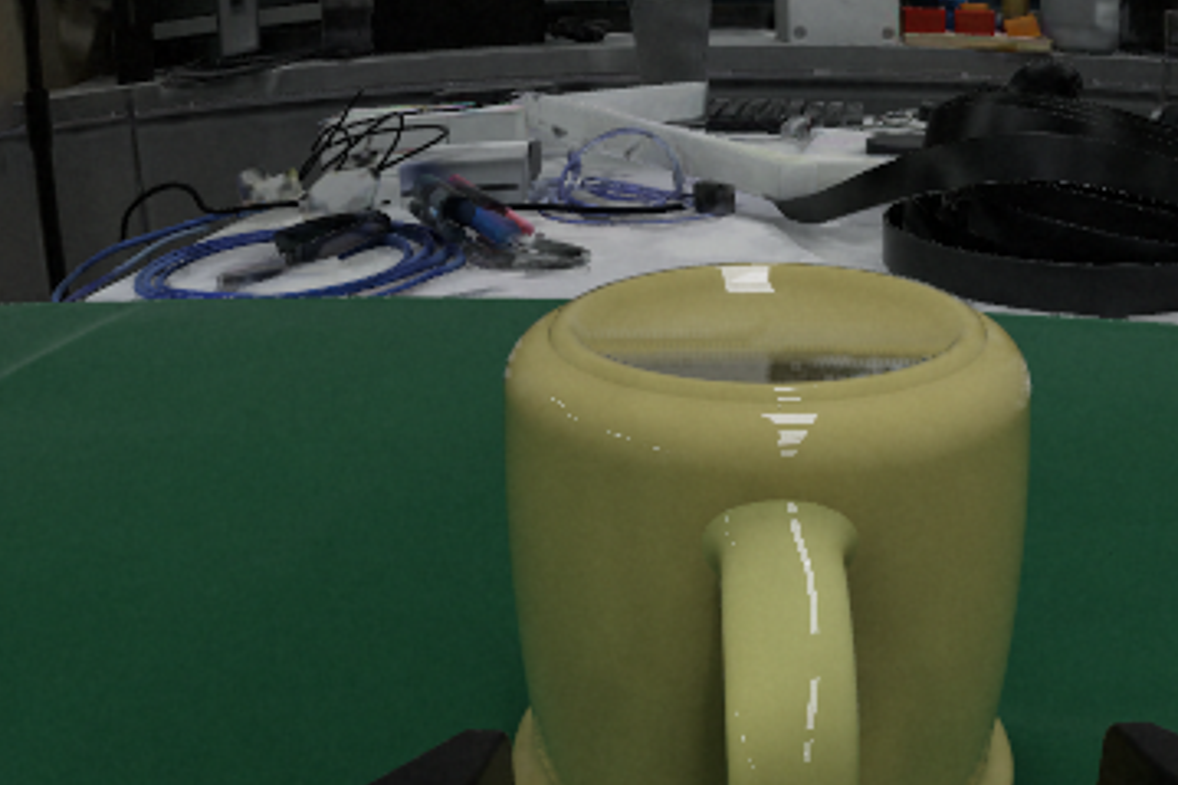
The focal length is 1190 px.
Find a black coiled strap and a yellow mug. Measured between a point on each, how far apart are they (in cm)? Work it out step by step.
Black coiled strap: pixel (1054, 224), depth ~ 58.2 cm
Yellow mug: pixel (759, 780), depth ~ 13.5 cm
Gap in the image plane ~ 23.6 cm
Depth gap = 58.2 - 13.5 = 44.7 cm
Straight-line distance = sqrt(gap in the image plane**2 + depth gap**2) = sqrt(23.6**2 + 44.7**2) = 50.5 cm
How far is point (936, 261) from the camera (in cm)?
60.2
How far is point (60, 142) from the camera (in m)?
1.483
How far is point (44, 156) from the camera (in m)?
1.330
